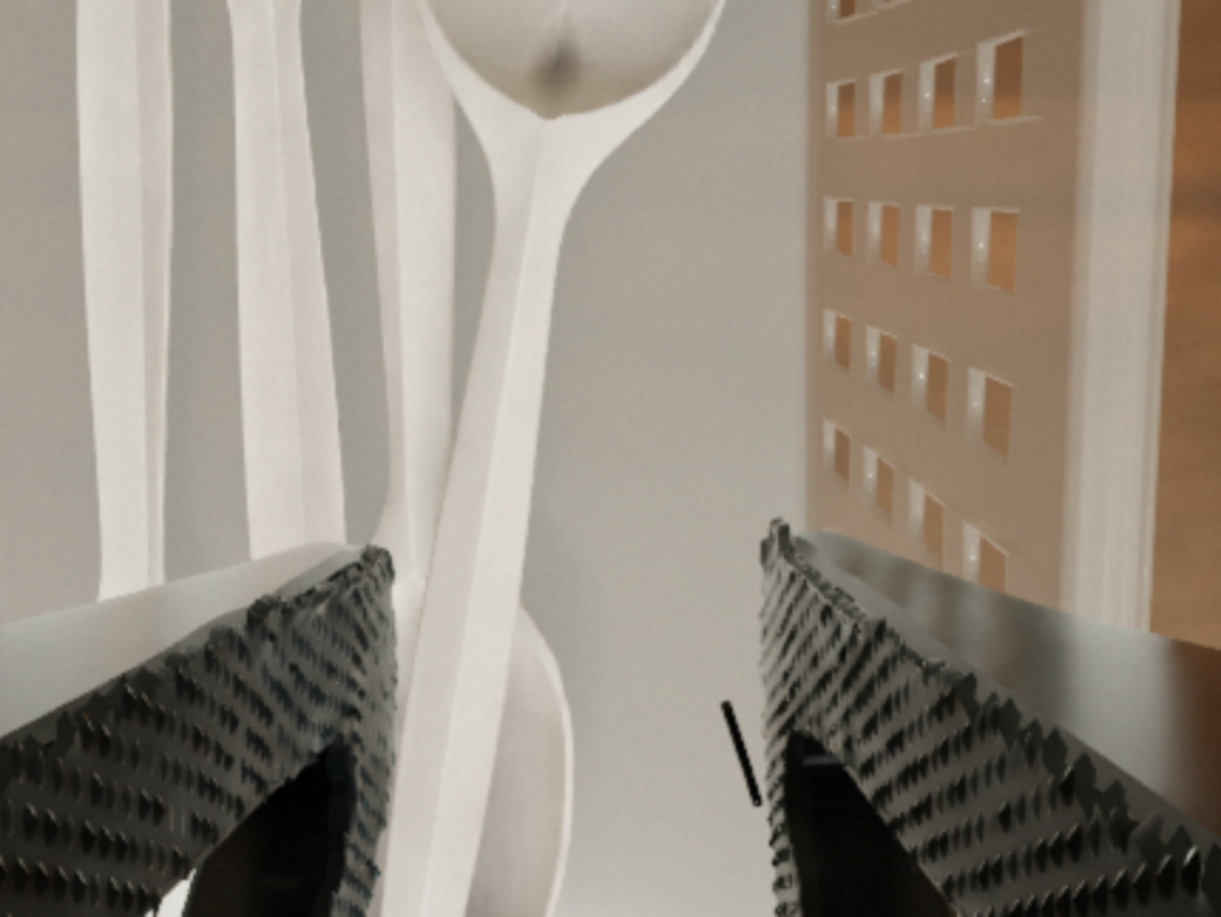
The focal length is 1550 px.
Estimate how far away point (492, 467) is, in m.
0.179
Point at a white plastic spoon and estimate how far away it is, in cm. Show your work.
Position in the image: (132, 160)
Edge pixels: (82, 248), (170, 248)
Size in the image = 170 - 82 = 88 px
Actual size ≈ 1.1 cm
Depth = focal length · actual size / size in the image = 1550 · 1.1 / 88 = 19.4 cm
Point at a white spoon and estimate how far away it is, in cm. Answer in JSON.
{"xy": [569, 69], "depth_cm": 18.6}
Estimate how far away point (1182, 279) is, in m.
0.199
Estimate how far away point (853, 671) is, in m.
0.069
